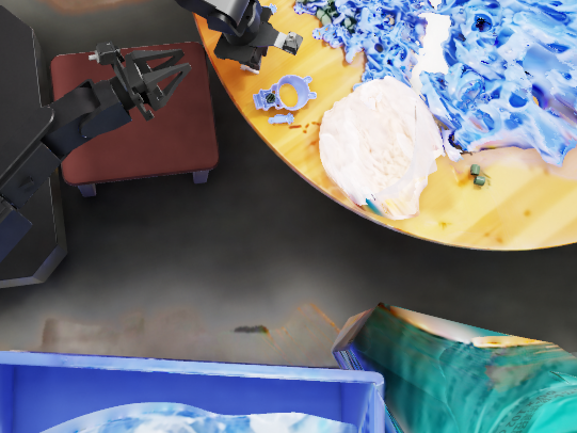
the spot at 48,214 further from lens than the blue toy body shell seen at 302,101 yes
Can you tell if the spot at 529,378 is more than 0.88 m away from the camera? yes
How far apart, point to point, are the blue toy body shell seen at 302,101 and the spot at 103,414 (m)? 0.82
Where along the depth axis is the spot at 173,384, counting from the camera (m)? 2.34
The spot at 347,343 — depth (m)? 2.11
